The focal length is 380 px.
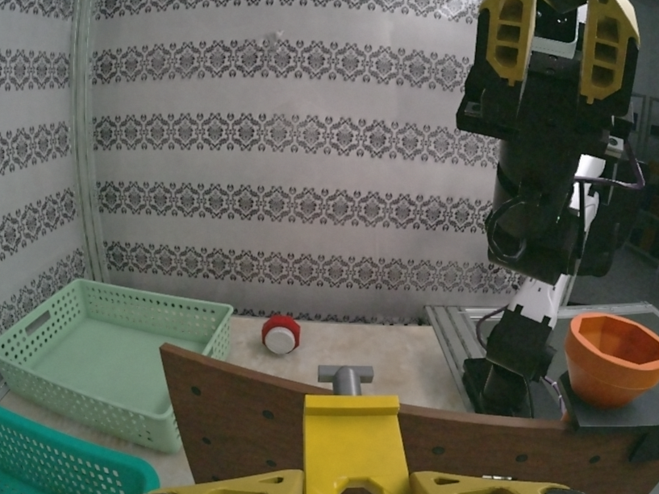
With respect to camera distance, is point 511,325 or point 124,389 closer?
point 511,325

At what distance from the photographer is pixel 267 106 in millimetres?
637

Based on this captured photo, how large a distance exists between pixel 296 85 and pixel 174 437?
1.885 feet

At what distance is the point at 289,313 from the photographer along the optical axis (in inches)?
31.29

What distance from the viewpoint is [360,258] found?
74.5 cm

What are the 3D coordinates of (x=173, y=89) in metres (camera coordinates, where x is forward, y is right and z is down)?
(0.622, -0.293, -0.288)

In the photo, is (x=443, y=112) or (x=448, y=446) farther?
(x=443, y=112)

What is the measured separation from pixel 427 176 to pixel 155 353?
575 millimetres

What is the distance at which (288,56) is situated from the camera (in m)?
0.603

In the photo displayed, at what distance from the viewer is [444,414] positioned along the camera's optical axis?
144mm

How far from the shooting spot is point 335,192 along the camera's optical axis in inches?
27.37

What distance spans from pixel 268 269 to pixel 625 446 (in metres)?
0.686

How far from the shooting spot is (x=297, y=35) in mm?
588

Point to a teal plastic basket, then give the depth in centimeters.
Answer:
[130, 470], 26.9 centimeters

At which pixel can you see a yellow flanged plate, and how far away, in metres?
[334,446], 0.083 metres

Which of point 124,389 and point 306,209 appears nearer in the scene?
point 124,389

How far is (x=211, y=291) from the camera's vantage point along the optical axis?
777 mm

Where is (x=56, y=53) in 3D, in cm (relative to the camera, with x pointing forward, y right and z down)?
(51.8, -51.9, -35.3)

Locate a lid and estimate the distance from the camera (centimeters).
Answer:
(285, 335), 58.4 centimeters

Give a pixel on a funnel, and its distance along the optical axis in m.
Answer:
(623, 366), 0.114 m

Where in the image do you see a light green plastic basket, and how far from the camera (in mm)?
(128, 392), 479 mm

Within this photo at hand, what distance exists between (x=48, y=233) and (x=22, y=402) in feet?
1.064
